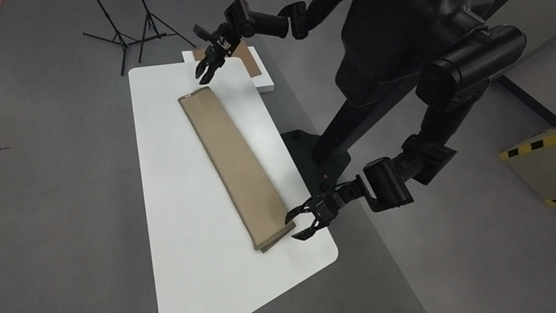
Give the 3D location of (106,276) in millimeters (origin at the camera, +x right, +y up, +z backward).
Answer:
(-1115, -780, -1100)

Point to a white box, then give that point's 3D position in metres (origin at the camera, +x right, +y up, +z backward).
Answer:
(261, 82), at (-0.191, 0.848, -1.947)

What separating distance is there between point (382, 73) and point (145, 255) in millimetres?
1679

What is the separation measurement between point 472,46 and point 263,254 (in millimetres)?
753

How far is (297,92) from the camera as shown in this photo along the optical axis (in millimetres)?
2098

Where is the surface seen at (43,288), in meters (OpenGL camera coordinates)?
(-1.433, -0.809, -1.034)

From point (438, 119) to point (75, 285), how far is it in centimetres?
202.4

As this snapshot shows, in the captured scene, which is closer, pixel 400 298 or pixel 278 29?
pixel 278 29

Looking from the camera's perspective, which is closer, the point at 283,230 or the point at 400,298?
the point at 283,230

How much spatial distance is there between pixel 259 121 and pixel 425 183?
70.2 centimetres

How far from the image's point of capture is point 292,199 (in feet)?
2.318

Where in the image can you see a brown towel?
[270,216]

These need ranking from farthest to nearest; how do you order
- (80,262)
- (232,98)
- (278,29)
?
(80,262) → (232,98) → (278,29)

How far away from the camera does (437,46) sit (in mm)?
356

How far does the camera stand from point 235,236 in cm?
61.1

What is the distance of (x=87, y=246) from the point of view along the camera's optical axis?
45.31 inches

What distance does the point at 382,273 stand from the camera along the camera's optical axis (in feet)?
4.415

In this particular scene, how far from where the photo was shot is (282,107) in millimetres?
1956

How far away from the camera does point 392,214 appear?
1.574 m
